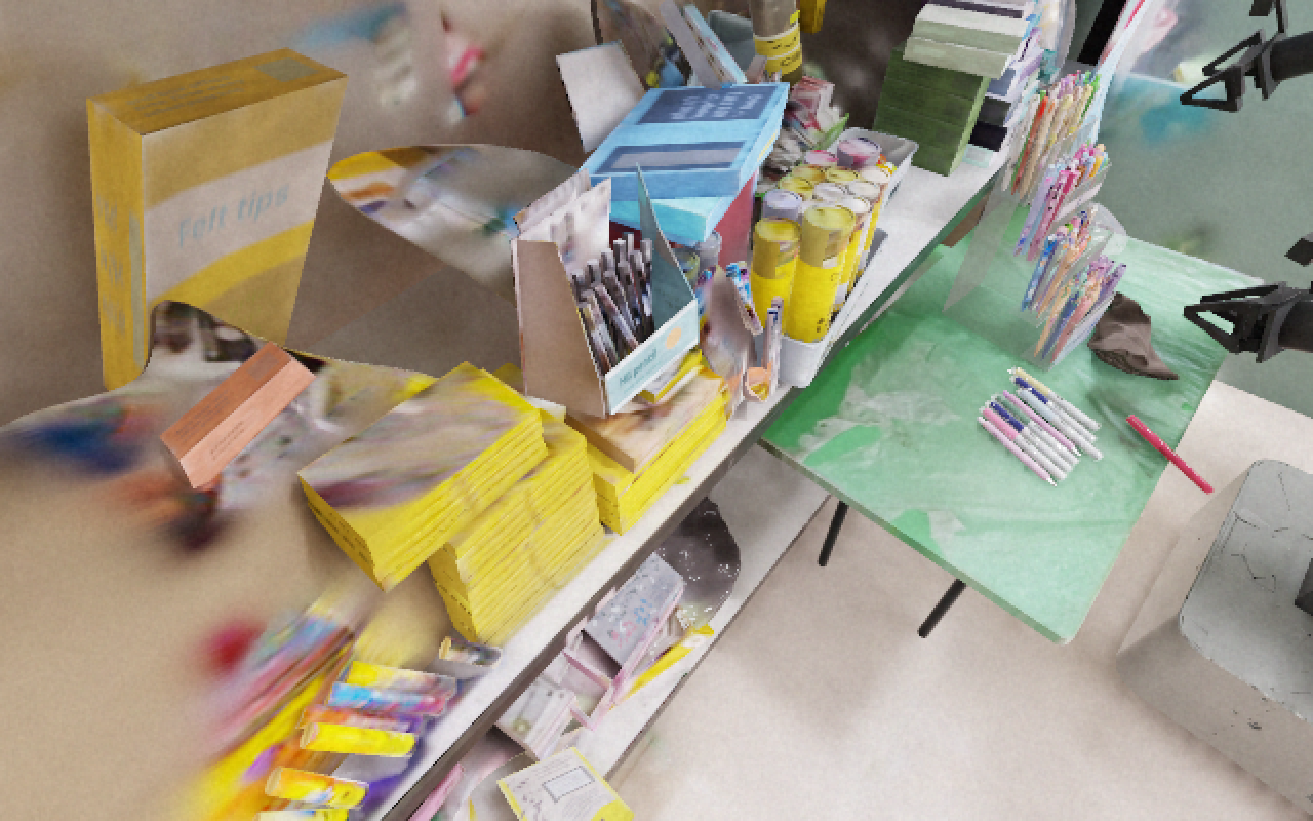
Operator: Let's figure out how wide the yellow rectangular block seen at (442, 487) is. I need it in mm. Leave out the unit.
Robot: 101
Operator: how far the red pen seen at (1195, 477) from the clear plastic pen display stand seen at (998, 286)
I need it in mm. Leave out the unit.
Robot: 366
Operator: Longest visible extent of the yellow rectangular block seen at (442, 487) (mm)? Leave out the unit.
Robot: 157
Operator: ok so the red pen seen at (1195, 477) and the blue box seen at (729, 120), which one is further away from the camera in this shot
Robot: red pen
